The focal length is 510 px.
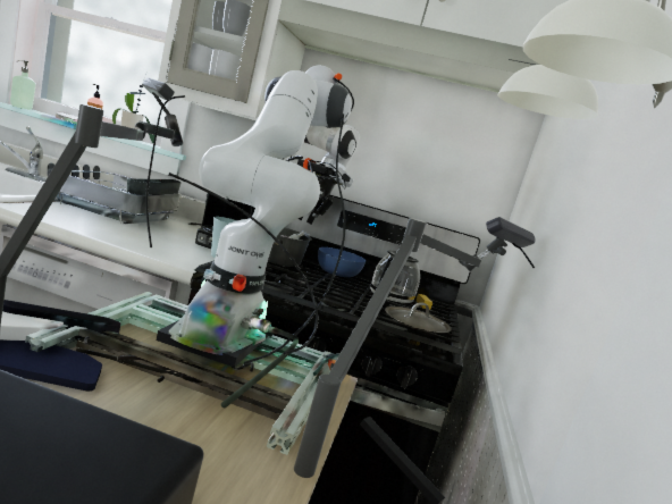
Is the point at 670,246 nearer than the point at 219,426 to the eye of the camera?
Yes

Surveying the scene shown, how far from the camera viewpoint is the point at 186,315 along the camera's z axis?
100.8cm

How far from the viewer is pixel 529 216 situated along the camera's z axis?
57.77 inches

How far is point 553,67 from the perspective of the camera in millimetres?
563

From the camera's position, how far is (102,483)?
1.609 feet

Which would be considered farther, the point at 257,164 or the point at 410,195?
the point at 410,195

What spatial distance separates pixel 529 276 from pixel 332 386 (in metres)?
0.687

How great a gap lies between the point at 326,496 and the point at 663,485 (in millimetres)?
1134

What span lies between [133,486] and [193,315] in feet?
1.712

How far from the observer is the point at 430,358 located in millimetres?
1277

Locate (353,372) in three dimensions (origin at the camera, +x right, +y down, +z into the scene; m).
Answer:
(0.047, 0.326, 1.348)

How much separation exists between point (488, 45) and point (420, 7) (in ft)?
0.766

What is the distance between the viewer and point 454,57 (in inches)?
60.29

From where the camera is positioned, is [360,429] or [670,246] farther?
[360,429]

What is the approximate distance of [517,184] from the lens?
1840 millimetres

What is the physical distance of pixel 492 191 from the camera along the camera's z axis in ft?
6.106

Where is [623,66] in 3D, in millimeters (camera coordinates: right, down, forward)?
(304, -195, 541)
